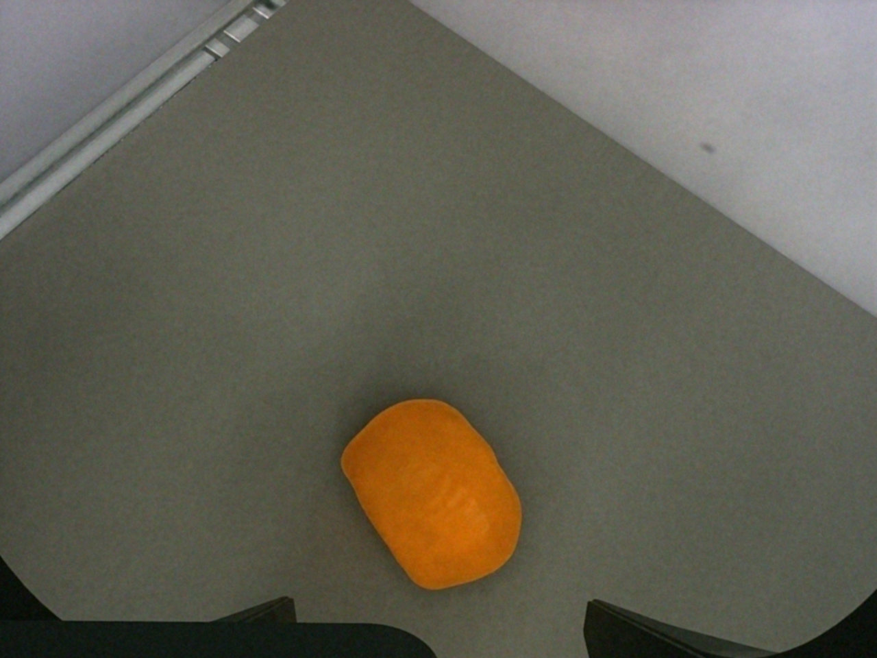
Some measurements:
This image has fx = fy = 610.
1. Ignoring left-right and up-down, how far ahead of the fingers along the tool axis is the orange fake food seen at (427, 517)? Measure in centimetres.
Around 8.7 centimetres forward.
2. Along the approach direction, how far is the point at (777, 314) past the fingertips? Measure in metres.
0.269 metres more.
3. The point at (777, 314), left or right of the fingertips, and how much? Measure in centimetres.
Maybe 22.8 centimetres to the right.
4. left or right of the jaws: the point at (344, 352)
Left!
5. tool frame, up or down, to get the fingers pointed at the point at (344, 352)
Shift down.
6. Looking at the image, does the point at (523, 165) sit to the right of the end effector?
Yes.
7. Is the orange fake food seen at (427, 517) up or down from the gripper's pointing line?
Shift down.
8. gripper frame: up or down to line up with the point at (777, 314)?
For pointing at the point at (777, 314), the required vertical shift in the gripper frame is down.
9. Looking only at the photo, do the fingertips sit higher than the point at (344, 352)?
No.
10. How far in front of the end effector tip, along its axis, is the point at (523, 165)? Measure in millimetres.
Roughly 313 millimetres.
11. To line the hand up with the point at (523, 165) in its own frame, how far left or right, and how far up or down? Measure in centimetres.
Move 5.6 centimetres to the right and 5.3 centimetres up.
